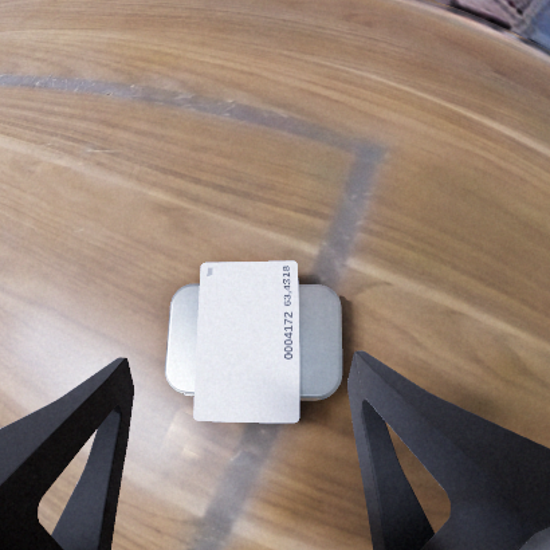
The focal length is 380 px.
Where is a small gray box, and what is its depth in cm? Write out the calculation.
Pixel: (313, 310)
Endpoints: (319, 284), (321, 399)
Size in the image = sqrt((321 - 319)^2 + (399 - 284)^2) = 115 px
Real size ≈ 6.2 cm
Depth = focal length * real size / size in the image = 380 * 6.2 / 115 = 20.5 cm
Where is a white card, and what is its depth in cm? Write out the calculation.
Pixel: (266, 341)
Endpoints: (246, 261), (246, 422)
Size in the image = 422 - 261 = 161 px
Real size ≈ 8.7 cm
Depth = focal length * real size / size in the image = 380 * 8.7 / 161 = 20.5 cm
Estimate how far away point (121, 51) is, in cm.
33.6
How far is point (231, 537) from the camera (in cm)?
18.4
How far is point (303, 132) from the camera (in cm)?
27.1
